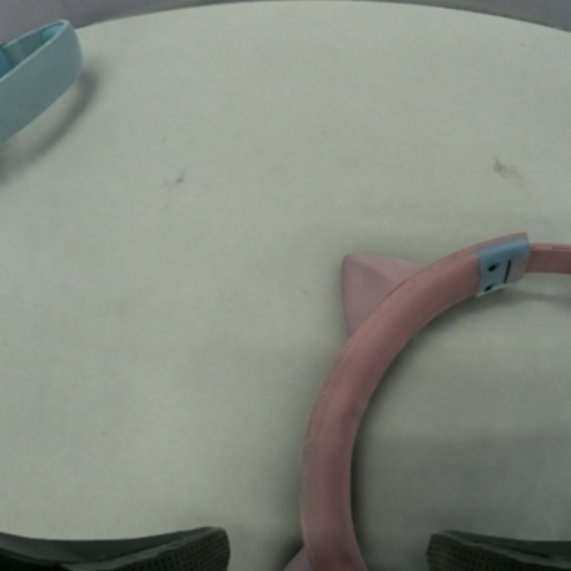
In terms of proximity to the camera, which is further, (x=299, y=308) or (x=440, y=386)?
(x=299, y=308)

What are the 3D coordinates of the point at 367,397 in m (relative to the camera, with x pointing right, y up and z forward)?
(0.028, -0.040, 0.135)

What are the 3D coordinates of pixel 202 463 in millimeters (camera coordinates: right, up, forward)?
(-34, -71, 148)

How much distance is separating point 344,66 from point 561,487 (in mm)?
301

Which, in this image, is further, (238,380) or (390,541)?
(238,380)

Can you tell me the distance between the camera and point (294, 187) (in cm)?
21.2

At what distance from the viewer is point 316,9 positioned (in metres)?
0.34

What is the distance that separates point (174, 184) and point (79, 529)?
18.8cm

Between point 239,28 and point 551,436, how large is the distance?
1.311 feet

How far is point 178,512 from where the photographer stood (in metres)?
0.14

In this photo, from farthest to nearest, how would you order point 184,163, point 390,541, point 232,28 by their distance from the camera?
point 232,28 → point 184,163 → point 390,541

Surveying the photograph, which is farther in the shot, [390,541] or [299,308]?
[299,308]

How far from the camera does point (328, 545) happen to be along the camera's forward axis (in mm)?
103

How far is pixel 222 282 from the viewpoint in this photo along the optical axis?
18.8 cm

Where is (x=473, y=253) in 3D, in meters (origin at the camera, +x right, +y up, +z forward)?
(0.070, 0.011, 0.137)

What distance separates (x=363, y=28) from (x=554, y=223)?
0.25m

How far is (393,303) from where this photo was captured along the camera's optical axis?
0.456ft

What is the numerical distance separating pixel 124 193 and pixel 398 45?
24.9 cm

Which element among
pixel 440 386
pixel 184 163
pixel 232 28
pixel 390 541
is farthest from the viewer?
pixel 232 28

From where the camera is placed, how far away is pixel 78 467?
0.15 metres

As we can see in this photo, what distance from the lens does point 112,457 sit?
15.1cm

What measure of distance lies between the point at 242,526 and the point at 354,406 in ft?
0.22

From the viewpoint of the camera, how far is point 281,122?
242mm
